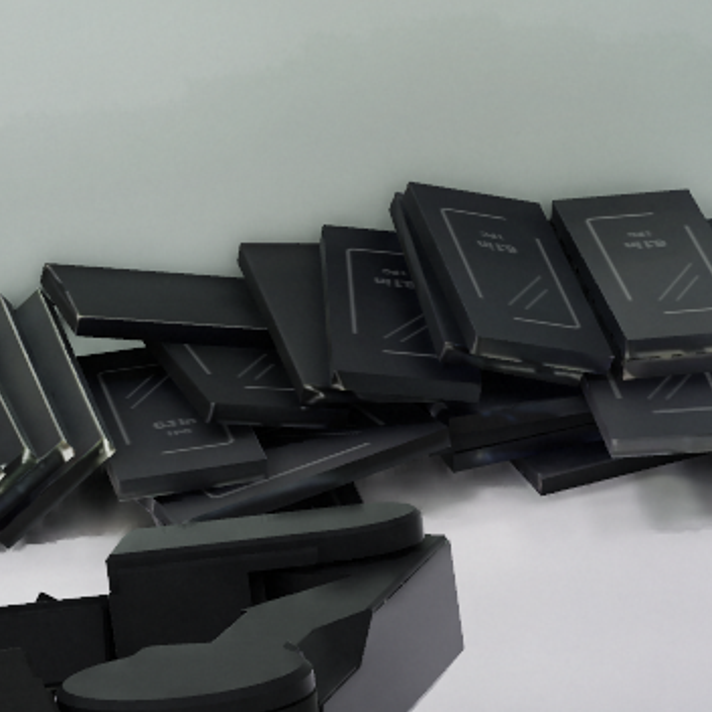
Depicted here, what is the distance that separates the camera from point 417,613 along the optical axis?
8.345 ft

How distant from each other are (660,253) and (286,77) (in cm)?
26.5

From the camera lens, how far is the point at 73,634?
2603mm

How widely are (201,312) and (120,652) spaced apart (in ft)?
1.798

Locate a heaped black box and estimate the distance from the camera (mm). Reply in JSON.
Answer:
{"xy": [452, 338], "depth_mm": 3025}

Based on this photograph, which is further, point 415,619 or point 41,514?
point 41,514

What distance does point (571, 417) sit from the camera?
3.083 m

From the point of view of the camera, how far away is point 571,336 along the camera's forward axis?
3046mm

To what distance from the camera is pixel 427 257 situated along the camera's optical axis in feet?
10.190

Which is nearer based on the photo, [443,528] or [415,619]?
[415,619]

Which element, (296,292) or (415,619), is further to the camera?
(296,292)

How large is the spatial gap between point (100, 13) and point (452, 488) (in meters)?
0.371

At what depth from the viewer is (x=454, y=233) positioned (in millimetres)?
3114

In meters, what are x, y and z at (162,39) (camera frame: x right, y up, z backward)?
(-0.122, 0.199, -3.075)

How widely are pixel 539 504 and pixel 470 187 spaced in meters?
0.247

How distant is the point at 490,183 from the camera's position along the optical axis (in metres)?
3.198

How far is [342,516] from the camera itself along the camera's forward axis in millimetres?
2612

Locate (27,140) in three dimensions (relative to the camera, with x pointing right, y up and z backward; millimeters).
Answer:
(-208, 136, -3087)
